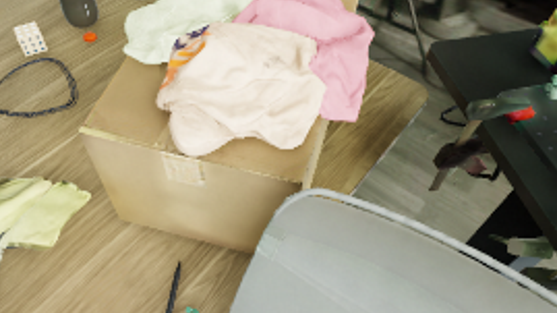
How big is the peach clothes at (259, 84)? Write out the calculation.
Physical span ≈ 23.9 cm
Edge pixels: (159, 91), (320, 80)
Span in pixels = sqrt((320 - 159)^2 + (91 - 80)^2) = 161 px
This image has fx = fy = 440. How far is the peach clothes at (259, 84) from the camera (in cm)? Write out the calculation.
Distance from the camera = focal length * physical span / span in pixels = 440 * 23.9 / 161 = 65.3 cm
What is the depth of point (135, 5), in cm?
126.8
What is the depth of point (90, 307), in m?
0.755
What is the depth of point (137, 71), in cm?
71.9
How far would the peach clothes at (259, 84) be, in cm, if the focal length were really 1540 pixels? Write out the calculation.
Distance from the camera = focal length * physical span / span in pixels = 1540 * 23.9 / 161 = 228.6 cm
